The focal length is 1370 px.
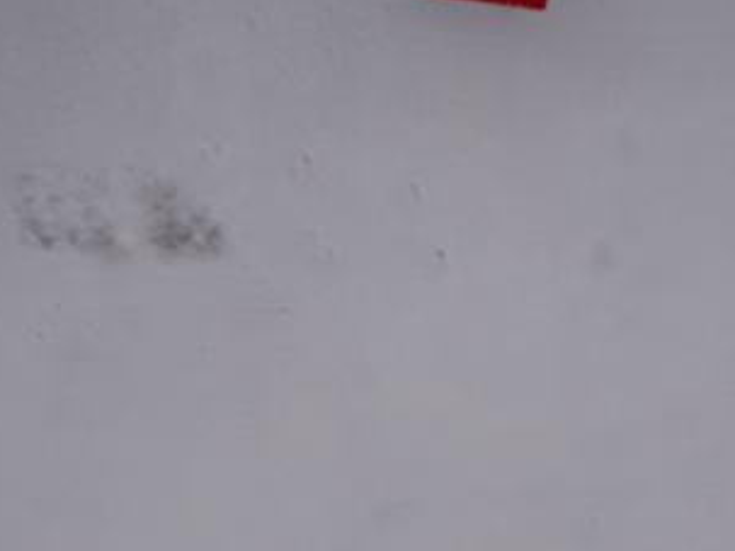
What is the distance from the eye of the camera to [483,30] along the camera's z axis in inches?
13.10

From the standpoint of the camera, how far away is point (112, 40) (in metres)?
0.339

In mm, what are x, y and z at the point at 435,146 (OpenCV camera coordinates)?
(17, -32, 346)

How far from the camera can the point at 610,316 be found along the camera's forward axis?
1.198 feet

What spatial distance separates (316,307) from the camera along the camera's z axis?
1.208ft

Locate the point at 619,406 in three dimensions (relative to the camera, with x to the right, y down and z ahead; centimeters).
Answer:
(7.0, 3.6, 37.7)

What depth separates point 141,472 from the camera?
39.4 cm

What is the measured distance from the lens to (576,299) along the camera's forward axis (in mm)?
363

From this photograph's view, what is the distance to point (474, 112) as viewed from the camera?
34.2 centimetres

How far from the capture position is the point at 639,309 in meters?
0.364

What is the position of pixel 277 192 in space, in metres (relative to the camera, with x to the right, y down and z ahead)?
(-0.022, -0.021, 0.354)

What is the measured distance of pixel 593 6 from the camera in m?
0.329

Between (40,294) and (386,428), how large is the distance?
9.9cm

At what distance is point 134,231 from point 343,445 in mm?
83

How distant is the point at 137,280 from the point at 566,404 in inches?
4.76
